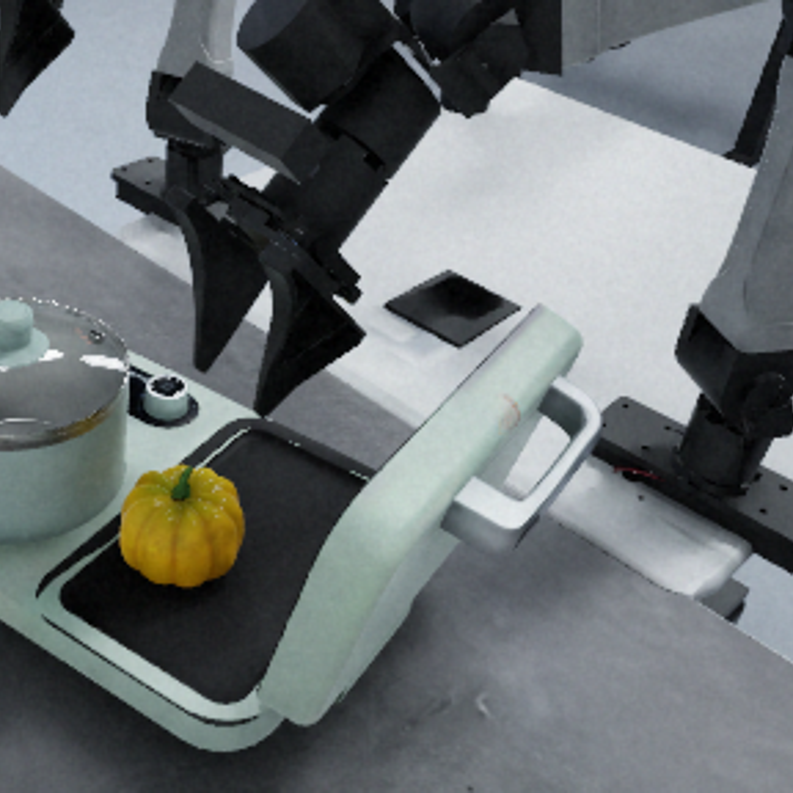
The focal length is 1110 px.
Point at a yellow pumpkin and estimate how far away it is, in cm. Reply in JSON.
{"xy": [199, 519], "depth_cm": 69.9}
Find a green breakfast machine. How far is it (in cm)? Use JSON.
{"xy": [351, 552], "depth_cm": 50.0}
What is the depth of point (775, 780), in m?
0.698
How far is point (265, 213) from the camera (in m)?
0.598
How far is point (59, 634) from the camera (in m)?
0.679
